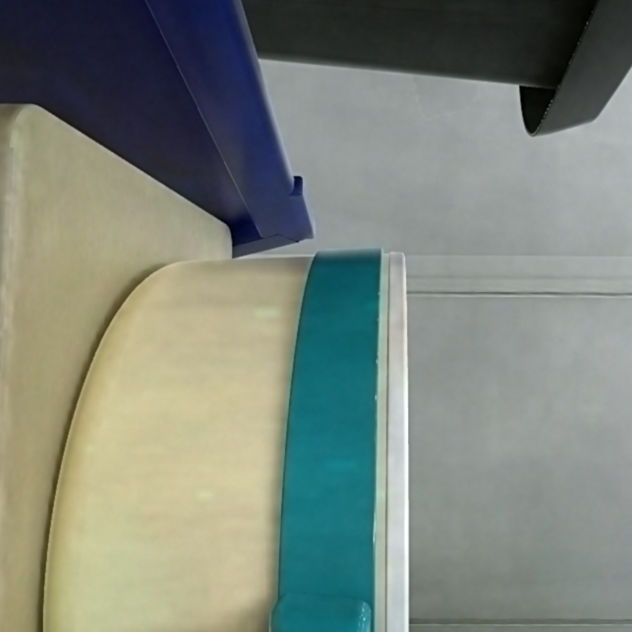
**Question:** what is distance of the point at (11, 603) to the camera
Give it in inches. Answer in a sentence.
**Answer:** From where the picture was taken, the point at (11, 603) is about 4.7 inches away.

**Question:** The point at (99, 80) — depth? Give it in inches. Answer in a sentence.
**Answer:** From where the picture was taken, the point at (99, 80) is about 6.8 inches away.

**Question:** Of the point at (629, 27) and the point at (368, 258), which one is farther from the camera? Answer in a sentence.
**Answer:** Of the point at (368, 258) and the point at (629, 27), the one with the larger depth is the point at (629, 27).

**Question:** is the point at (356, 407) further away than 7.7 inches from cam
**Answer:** No.

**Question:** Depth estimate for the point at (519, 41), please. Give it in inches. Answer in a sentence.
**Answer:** The distance between the lens and the point at (519, 41) is 15.7 inches.

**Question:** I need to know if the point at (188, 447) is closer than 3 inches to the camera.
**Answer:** No.

